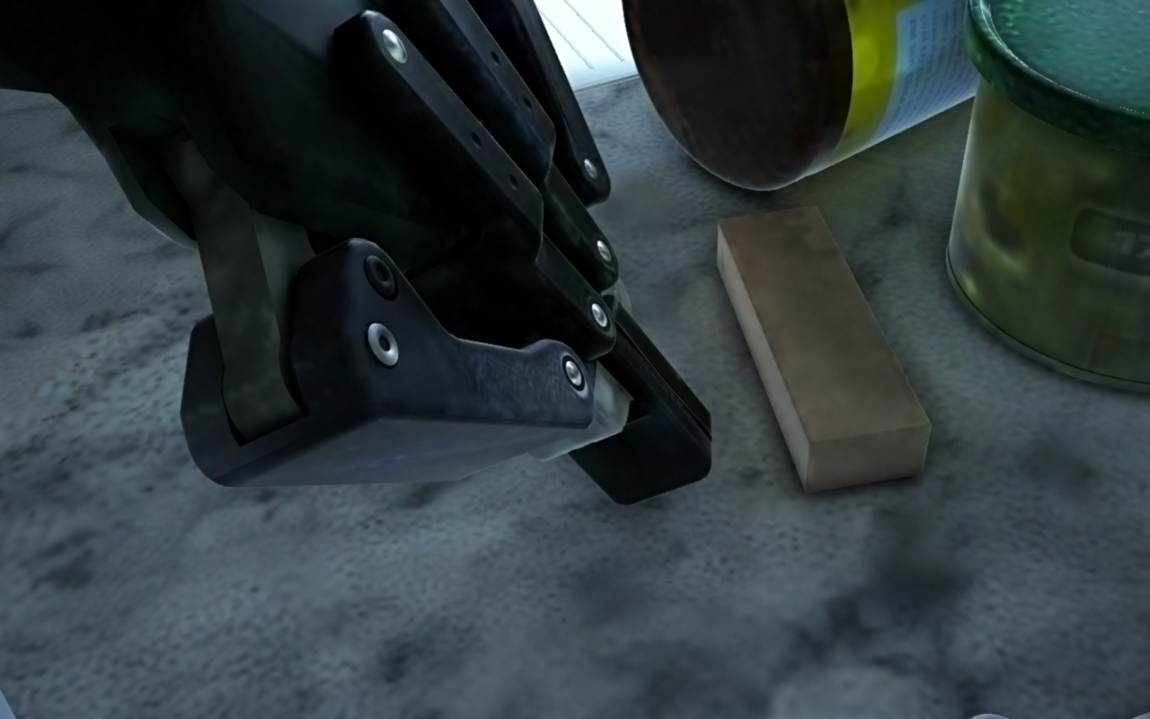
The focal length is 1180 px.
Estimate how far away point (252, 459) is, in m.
0.136
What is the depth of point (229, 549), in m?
0.239
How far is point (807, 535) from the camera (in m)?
0.232
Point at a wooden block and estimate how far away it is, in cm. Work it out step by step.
Position in the image: (856, 404)
Opposite edges: (758, 370), (878, 323)
Apparent span = √((878 - 758)² + (370 - 323)²) = 129 px
True span ≈ 2.8 cm
Depth = focal length × true span / apparent span = 1180 × 2.8 / 129 = 25.6 cm
